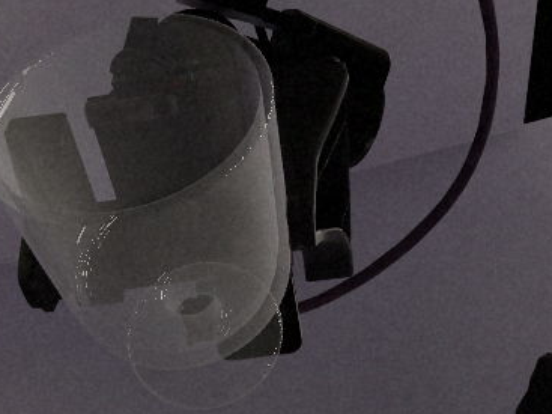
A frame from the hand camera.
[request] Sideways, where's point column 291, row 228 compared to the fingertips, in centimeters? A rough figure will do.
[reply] 2 centimeters right
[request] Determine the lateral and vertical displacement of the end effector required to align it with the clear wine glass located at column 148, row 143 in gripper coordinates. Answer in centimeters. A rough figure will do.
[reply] 2 centimeters left / 2 centimeters down
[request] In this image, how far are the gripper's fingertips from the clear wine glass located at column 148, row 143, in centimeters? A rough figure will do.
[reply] Around 12 centimeters
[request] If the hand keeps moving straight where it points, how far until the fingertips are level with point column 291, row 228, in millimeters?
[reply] Around 71 millimeters
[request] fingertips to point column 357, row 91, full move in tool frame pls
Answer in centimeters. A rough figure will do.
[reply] 8 centimeters right / 4 centimeters down / 25 centimeters forward
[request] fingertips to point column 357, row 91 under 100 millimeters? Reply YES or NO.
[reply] NO
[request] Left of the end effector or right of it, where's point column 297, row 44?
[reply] Right
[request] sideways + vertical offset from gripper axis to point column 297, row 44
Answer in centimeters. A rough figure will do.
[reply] 5 centimeters right / 2 centimeters down
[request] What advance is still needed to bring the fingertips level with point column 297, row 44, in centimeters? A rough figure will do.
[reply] Around 25 centimeters
